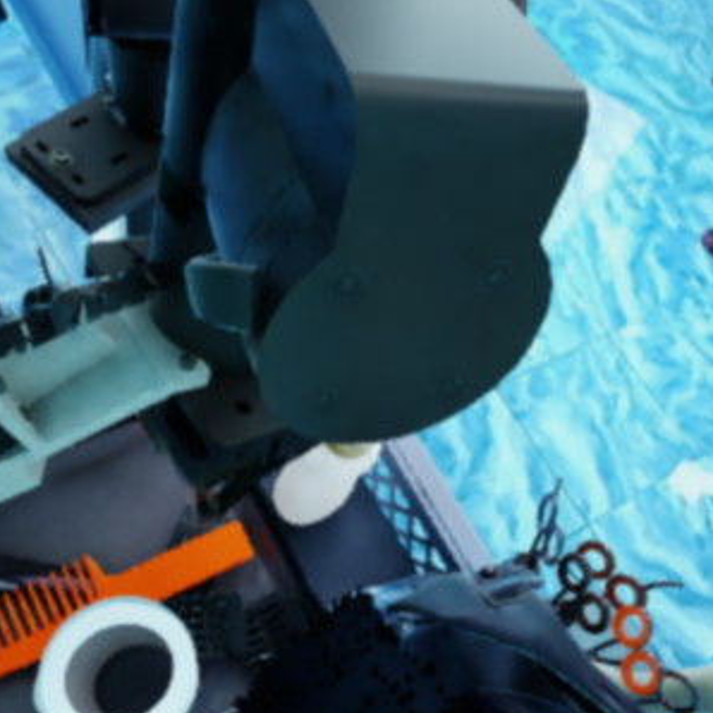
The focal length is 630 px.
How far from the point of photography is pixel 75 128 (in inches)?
19.59

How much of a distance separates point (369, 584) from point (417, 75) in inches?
13.85

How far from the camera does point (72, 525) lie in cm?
36.1

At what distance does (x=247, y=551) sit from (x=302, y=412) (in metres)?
0.263

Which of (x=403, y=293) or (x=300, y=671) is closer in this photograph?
(x=403, y=293)

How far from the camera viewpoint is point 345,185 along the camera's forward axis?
0.314 ft

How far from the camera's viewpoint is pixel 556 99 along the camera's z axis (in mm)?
101

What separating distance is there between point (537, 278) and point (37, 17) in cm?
132.9

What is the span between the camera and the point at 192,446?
210 millimetres

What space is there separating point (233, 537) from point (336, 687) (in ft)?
0.507

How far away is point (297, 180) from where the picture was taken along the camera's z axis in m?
0.114

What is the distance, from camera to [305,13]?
4.22 inches

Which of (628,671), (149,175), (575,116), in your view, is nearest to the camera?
(575,116)

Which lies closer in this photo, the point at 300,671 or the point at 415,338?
the point at 415,338

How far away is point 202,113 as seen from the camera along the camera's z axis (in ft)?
0.552

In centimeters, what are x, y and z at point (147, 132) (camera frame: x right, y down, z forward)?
(-15.1, -15.2, 49.5)

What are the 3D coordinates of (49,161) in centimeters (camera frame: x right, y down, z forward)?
(-21.3, -12.8, 46.9)
